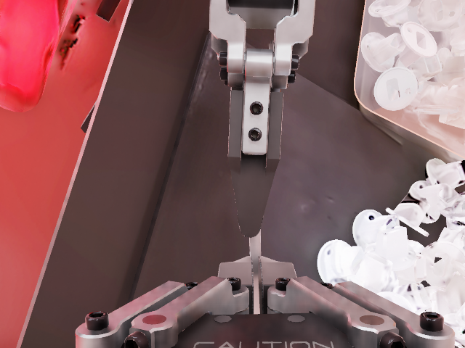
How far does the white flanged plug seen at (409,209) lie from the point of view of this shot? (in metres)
Approximately 0.357 m

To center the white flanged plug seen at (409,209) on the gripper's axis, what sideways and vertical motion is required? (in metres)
0.110 m to the right and 0.000 m up

